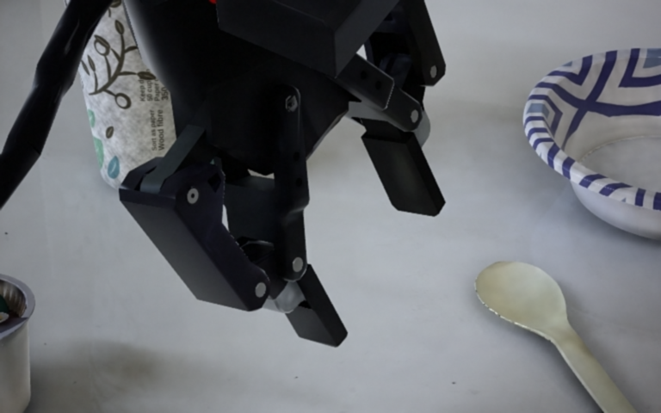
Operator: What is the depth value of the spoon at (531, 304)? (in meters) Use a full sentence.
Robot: Measured from the camera, the spoon at (531, 304) is 0.711 m away.
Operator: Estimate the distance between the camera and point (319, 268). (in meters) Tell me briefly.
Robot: The photo places point (319, 268) at a depth of 0.737 m.
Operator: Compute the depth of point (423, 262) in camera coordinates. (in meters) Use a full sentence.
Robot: From where the picture was taken, point (423, 262) is about 0.742 m away.
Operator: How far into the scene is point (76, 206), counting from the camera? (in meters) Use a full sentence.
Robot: The estimated depth of point (76, 206) from the camera is 0.780 m.
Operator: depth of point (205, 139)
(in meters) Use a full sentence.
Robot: The distance from the camera to point (205, 139) comes out to 0.532 m.
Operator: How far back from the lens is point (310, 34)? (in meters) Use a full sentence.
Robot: The estimated depth of point (310, 34) from the camera is 0.431 m.
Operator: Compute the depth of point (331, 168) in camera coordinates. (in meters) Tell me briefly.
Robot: Point (331, 168) has a depth from the camera of 0.812 m.
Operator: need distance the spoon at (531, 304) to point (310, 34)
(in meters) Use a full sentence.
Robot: Going straight from the spoon at (531, 304) to point (310, 34) covers 0.308 m.
